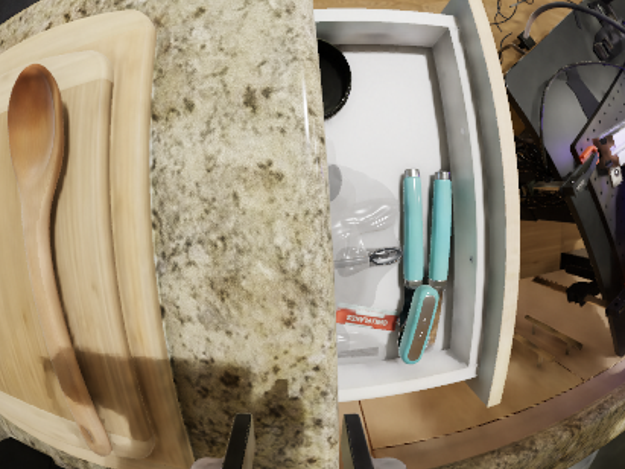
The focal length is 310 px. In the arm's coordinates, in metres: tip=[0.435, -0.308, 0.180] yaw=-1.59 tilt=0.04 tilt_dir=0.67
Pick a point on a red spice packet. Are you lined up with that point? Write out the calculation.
Red spice packet: pixel (374, 320)
Where the gripper would land: (301, 338)
Gap right in the image ≈ 0.082 m
Gap up in the image ≈ -0.035 m, after correcting for the viewing angle (in raw pixels, the point is above the landing spot)
Image right, in the arm's axes = (cos(yaw), sin(yaw)) = (cos(-1.59), sin(-1.59)) = (-0.019, -1.000)
Image up, in the arm's axes = (-sin(yaw), cos(yaw)) = (1.000, -0.019)
Move = gap right × image right + gap up × image up = 0.082 × (-0.019, -1.000) + (-0.035) × (1.000, -0.019) = (-0.037, -0.081) m
New position = tip + move = (0.435, -0.308) + (-0.037, -0.081) = (0.398, -0.389) m
Length of the move = √((-0.037)² + (-0.081)²) = 0.089 m
Lined up (within 0.02 m)? 0.089 ≥ 0.02, so no
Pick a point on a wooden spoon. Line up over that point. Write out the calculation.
Wooden spoon: pixel (40, 174)
Where the gripper would land: (301, 338)
Gap right in the image ≈ -0.177 m
Gap up in the image ≈ 0.118 m
Image right, in the arm's axes = (cos(yaw), sin(yaw)) = (cos(-1.59), sin(-1.59)) = (-0.019, -1.000)
Image up, in the arm's axes = (-sin(yaw), cos(yaw)) = (1.000, -0.019)
Move = gap right × image right + gap up × image up = -0.177 × (-0.019, -1.000) + 0.118 × (1.000, -0.019) = (0.121, 0.175) m
New position = tip + move = (0.435, -0.308) + (0.121, 0.175) = (0.556, -0.133) m
Length of the move = √(0.121² + 0.175²) = 0.213 m
Lined up before moving (within 0.02 m)? 0.213 ≥ 0.02, so no
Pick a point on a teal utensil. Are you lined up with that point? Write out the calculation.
Teal utensil: pixel (420, 325)
Where the gripper would land: (301, 338)
Gap right in the image ≈ 0.122 m
Gap up in the image ≈ -0.027 m, after correcting for the viewing angle (in raw pixels, the point is above the landing spot)
Image right, in the arm's axes = (cos(yaw), sin(yaw)) = (cos(-1.59), sin(-1.59)) = (-0.019, -1.000)
Image up, in the arm's axes = (-sin(yaw), cos(yaw)) = (1.000, -0.019)
Move = gap right × image right + gap up × image up = 0.122 × (-0.019, -1.000) + (-0.027) × (1.000, -0.019) = (-0.029, -0.121) m
New position = tip + move = (0.435, -0.308) + (-0.029, -0.121) = (0.406, -0.429) m
Length of the move = √((-0.029)² + (-0.121)²) = 0.124 m
Lined up (within 0.02 m)? 0.124 ≥ 0.02, so no
